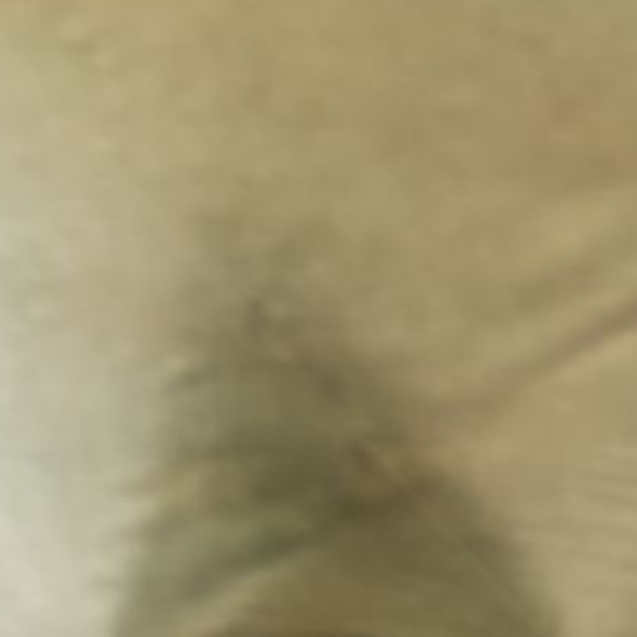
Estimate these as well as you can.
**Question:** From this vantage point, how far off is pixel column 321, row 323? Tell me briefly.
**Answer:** Close to 123 mm.

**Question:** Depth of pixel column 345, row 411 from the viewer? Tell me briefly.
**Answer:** 124 mm.

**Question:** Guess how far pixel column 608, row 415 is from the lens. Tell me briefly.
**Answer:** 123 mm or so.

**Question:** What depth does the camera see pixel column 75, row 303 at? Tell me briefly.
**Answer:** It's roughly 124 mm from the lens.

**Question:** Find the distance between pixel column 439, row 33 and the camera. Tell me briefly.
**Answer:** The camera is 121 mm from pixel column 439, row 33.

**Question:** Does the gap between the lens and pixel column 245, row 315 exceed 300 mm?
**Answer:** No.

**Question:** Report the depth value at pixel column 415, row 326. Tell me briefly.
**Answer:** Around 123 mm.

